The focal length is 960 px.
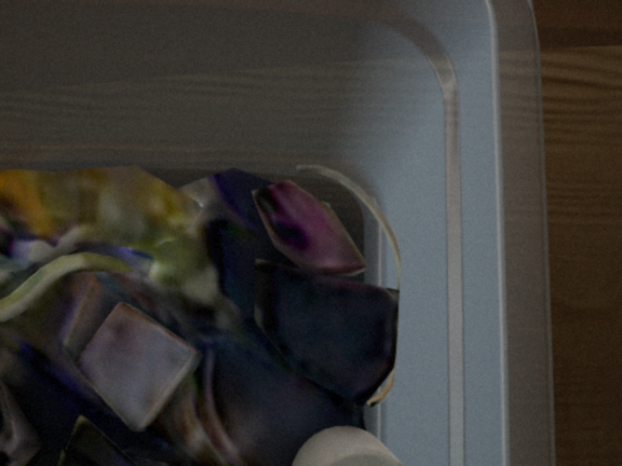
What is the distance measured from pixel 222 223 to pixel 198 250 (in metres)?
0.016

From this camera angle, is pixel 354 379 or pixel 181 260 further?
pixel 181 260

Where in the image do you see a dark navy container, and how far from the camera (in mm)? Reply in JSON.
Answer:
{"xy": [363, 323], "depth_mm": 378}

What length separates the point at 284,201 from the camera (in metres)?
0.384

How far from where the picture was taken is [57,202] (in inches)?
16.15

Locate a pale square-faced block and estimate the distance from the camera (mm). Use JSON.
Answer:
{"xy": [136, 357], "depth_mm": 379}

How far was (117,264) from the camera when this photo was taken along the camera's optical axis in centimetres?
40.6

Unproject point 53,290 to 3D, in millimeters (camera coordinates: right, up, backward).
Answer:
(-107, -24, -404)

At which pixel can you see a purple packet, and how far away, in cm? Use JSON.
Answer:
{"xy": [310, 241], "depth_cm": 38.0}

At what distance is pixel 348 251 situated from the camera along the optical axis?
15.04 inches

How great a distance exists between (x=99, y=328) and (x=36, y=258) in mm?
46

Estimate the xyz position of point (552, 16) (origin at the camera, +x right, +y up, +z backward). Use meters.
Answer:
(0.233, 0.209, -0.921)

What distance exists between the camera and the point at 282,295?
382mm

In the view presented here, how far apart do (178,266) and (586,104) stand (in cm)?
20.3

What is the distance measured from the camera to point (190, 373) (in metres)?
0.386

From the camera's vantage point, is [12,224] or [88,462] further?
[12,224]

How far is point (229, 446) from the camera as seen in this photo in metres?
0.379

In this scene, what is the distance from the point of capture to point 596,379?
0.417 m

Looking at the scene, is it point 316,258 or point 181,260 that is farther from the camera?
point 181,260

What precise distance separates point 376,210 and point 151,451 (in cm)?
12.9
